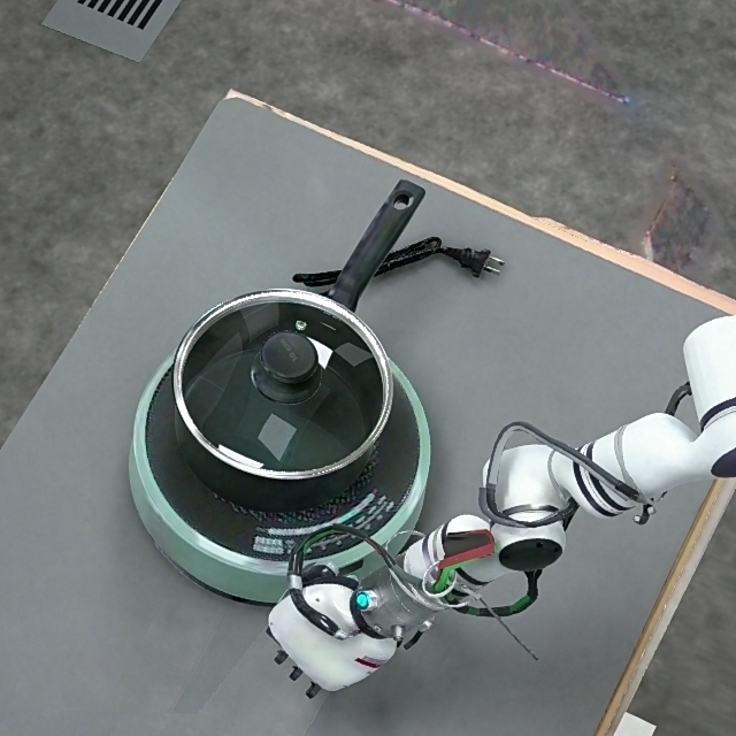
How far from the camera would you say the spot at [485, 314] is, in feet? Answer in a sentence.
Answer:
The distance from the camera to the spot at [485, 314] is 8.9 ft.
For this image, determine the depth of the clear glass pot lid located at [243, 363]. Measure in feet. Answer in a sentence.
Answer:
The range from the camera to the clear glass pot lid located at [243, 363] is 8.0 ft.
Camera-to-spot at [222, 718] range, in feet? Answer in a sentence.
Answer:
From the viewpoint of this photo, the spot at [222, 718] is 8.0 ft away.
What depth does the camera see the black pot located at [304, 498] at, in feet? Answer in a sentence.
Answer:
The camera depth at the black pot located at [304, 498] is 8.0 ft.
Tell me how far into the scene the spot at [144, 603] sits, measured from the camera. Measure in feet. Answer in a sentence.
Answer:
Along the camera's viewing axis, the spot at [144, 603] is 8.2 ft out.
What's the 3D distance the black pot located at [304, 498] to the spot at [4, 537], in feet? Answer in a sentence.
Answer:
As the crow flies, the black pot located at [304, 498] to the spot at [4, 537] is 0.9 ft.
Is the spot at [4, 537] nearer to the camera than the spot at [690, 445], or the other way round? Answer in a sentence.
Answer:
Between the spot at [690, 445] and the spot at [4, 537], the one more in the foreground is the spot at [690, 445].
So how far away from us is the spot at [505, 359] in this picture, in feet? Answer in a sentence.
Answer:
The range from the camera to the spot at [505, 359] is 8.8 ft.
